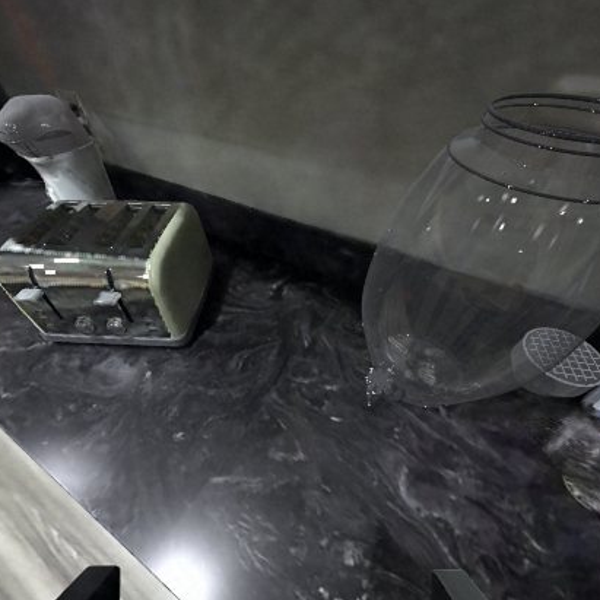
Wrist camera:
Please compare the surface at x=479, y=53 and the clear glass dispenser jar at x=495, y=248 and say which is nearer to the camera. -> The clear glass dispenser jar at x=495, y=248 is nearer.
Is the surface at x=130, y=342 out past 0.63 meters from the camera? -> No.
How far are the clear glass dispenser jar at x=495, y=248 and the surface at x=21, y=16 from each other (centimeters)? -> Roughly 107.9 centimeters.
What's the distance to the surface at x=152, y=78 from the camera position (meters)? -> Estimated at 0.646 meters.
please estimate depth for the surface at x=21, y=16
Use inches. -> 29.1 inches.
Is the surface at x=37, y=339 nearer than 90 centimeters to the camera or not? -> Yes.
